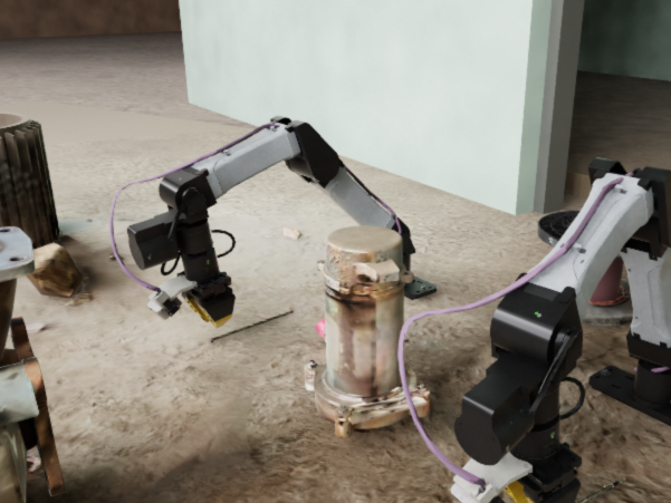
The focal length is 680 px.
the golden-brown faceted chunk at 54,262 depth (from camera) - 1.5 m
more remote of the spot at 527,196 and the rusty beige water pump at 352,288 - The spot at 527,196
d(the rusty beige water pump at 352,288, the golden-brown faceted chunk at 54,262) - 0.9 m
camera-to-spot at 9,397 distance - 0.7 m
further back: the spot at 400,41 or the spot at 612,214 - The spot at 400,41
